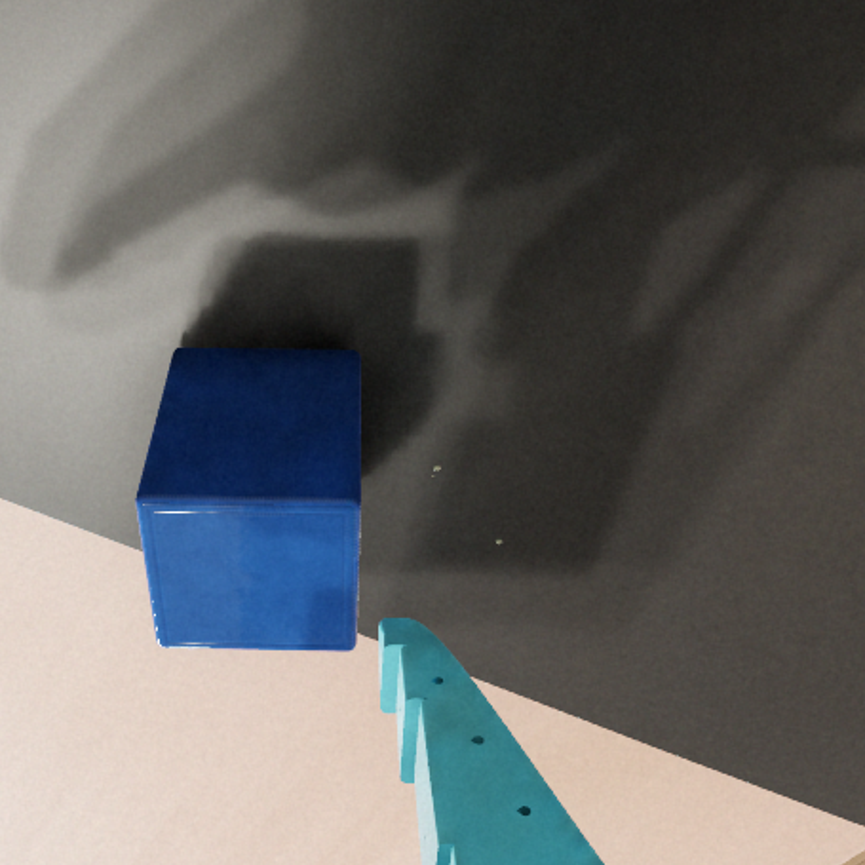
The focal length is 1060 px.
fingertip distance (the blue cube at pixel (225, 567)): 8 mm
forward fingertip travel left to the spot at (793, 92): 37 mm
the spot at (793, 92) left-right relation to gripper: right
